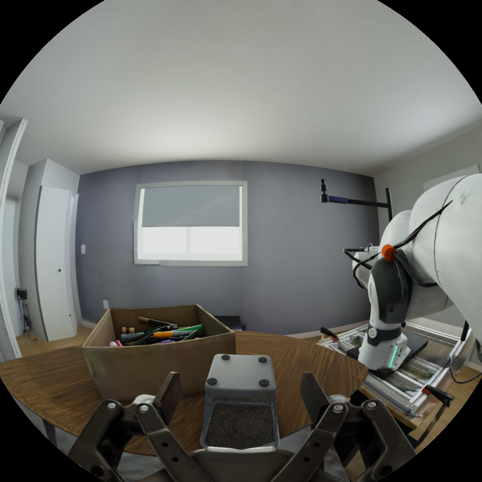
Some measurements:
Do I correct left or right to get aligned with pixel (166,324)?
Left.
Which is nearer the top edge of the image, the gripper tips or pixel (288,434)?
The gripper tips.
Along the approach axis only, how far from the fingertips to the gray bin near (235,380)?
35mm.
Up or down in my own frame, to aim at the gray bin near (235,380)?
Down.
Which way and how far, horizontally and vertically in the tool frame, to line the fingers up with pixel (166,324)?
174mm left; 86mm down.
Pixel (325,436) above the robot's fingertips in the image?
No.
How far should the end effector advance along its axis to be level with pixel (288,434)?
31mm.
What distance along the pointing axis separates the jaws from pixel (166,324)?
273mm.
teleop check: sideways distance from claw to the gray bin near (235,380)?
6mm left.
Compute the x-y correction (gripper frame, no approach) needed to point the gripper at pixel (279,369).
77mm right; 149mm down.
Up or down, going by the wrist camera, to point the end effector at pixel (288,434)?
Down.
